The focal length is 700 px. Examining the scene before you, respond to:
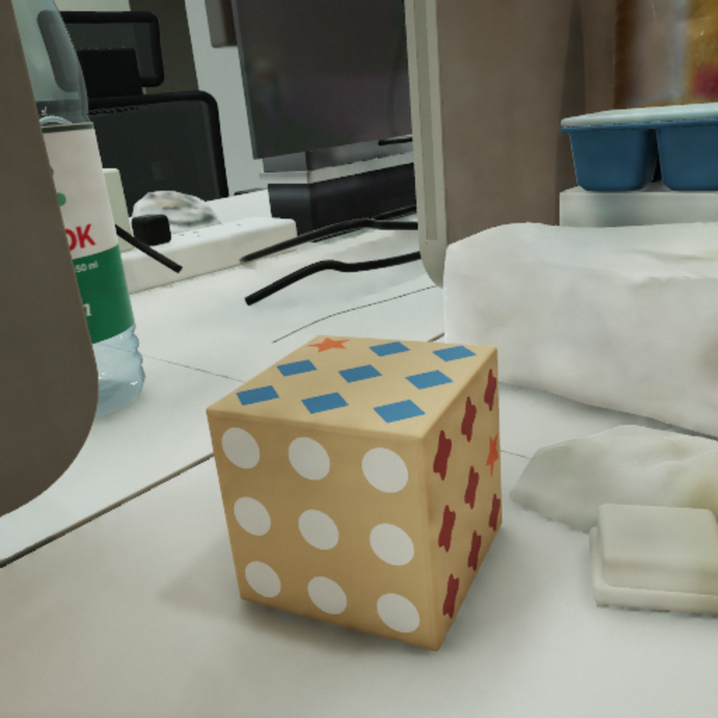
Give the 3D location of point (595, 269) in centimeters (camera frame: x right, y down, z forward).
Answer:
(8.8, -3.3, 26.1)

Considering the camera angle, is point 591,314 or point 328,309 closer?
point 591,314

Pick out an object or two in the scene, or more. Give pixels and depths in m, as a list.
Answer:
- blue tray (595, 139): 0.287 m
- cream strip (633, 568): 0.166 m
- wooden puzzle cube (310, 450): 0.157 m

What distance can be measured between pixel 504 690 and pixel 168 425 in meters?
0.191

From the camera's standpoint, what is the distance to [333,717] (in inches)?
5.84

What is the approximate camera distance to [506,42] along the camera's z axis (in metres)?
0.362

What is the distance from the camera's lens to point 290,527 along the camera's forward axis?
0.168 m

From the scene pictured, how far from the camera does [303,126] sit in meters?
0.578

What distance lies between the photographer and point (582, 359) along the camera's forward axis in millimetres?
270

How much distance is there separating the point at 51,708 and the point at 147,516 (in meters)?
0.078

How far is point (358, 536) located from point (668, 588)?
0.075m

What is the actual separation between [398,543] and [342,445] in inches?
1.00

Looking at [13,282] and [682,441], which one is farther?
[682,441]

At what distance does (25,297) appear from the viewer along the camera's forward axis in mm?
196

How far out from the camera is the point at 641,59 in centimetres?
38.4

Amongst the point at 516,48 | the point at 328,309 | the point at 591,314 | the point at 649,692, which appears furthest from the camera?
the point at 328,309

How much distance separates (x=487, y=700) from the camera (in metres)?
0.149

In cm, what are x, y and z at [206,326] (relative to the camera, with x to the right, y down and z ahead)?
(-9.5, -2.1, 43.8)
